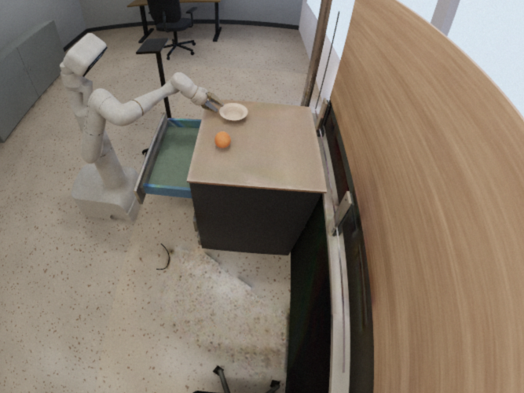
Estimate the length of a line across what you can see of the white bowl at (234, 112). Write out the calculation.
Physical size ≈ 15.5 cm
Opposite edges: (219, 112), (248, 112)
Size in the image = 248 - 219 = 29 px
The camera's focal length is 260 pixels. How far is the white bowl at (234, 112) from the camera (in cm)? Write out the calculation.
Distance = focal length · physical size / size in the image = 260 · 15.5 / 29 = 139.0 cm
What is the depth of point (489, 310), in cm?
26.2
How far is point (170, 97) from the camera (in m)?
2.942
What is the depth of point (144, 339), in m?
1.402
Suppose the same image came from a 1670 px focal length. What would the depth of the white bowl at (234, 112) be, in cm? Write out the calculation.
Distance = focal length · physical size / size in the image = 1670 · 15.5 / 29 = 892.6 cm
